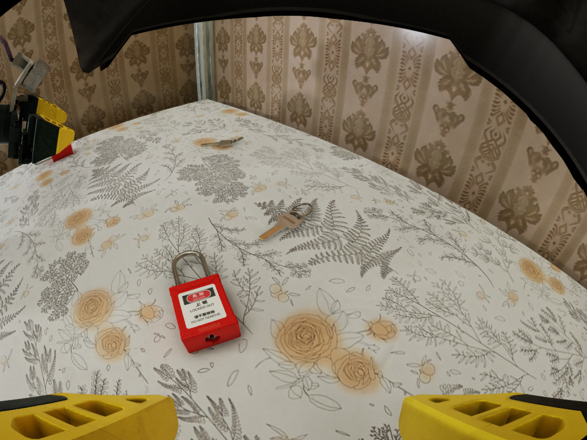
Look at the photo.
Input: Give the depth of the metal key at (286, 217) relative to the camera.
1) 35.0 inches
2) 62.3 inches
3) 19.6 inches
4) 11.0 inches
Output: 4)
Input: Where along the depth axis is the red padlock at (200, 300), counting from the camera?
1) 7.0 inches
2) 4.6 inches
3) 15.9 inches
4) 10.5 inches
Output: 1)
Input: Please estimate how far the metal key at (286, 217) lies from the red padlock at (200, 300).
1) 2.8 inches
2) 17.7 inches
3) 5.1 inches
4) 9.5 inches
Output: 3)
